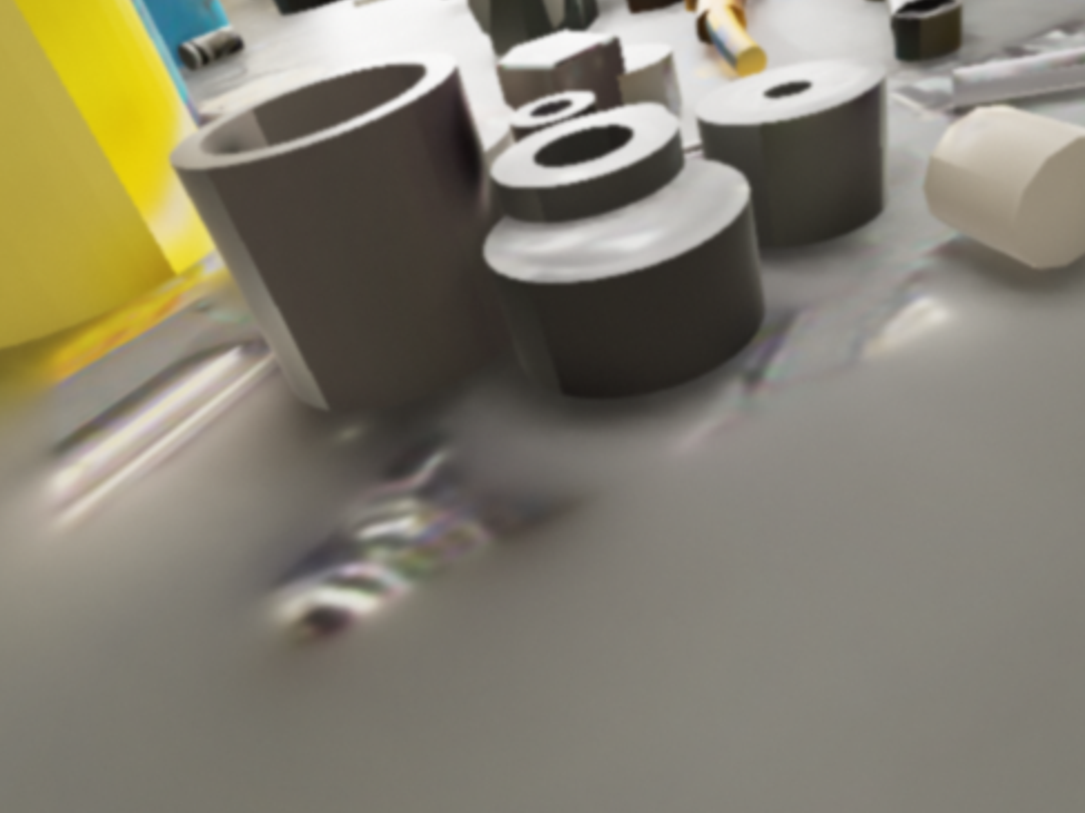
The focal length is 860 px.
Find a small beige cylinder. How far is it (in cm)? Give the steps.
Pixel: (1012, 199)
Opposite edges: (1002, 251), (1046, 118)
Size in the image = √((1046 - 1002)² + (251 - 118)²) = 140 px
Physical size ≈ 2.3 cm
Depth = focal length · physical size / size in the image = 860 · 2.3 / 140 = 14.1 cm
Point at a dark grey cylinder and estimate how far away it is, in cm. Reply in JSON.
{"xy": [820, 152], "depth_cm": 16.3}
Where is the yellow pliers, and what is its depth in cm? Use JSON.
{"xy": [714, 7], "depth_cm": 29.8}
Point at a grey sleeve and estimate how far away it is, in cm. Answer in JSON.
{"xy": [355, 263], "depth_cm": 14.8}
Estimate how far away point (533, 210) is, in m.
0.157
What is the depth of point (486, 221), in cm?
16.2
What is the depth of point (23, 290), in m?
0.236
